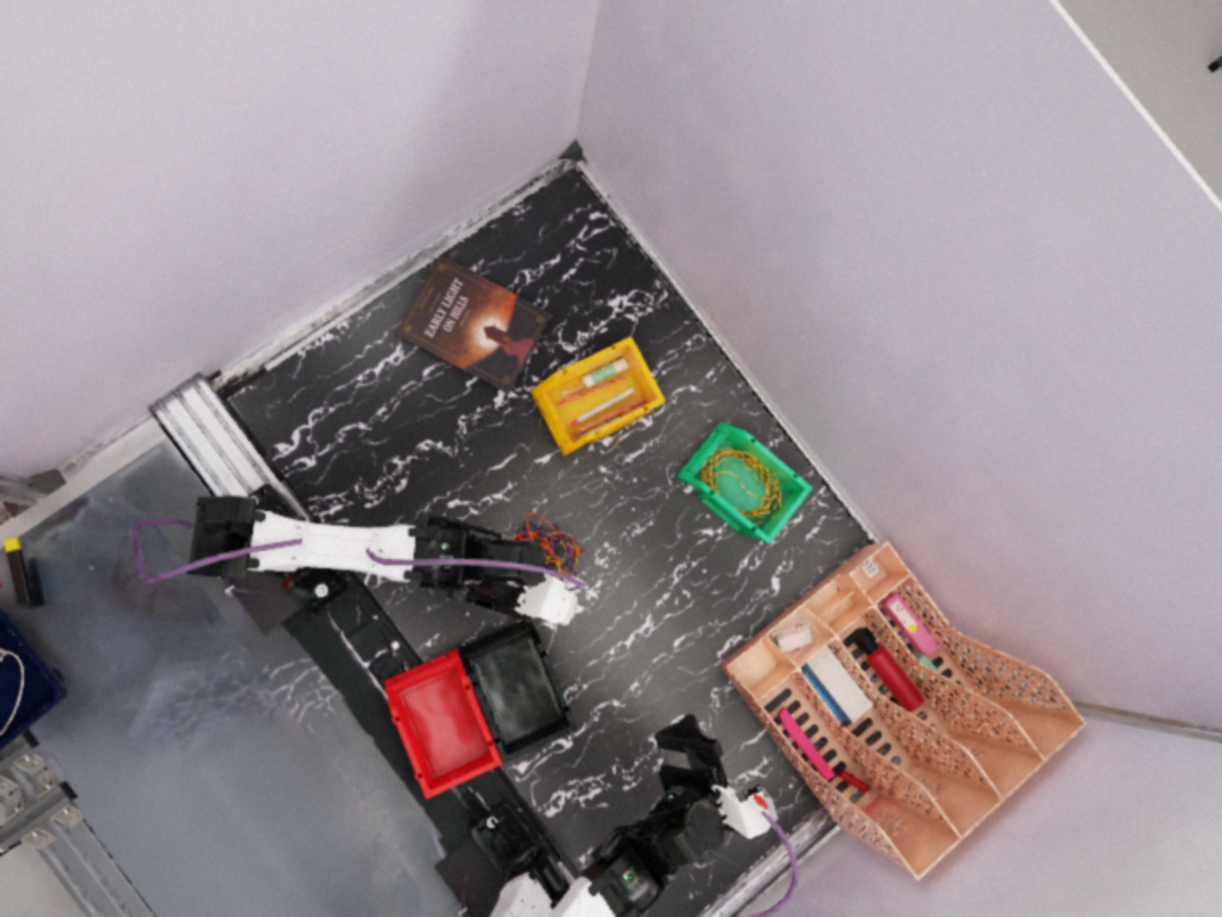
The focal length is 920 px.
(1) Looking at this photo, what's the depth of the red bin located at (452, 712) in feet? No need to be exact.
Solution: 5 feet
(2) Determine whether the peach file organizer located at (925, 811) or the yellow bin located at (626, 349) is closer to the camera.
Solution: The peach file organizer
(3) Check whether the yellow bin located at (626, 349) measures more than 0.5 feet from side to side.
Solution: Yep
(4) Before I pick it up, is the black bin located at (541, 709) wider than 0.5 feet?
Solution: Nope
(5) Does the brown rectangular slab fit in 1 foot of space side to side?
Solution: Yep
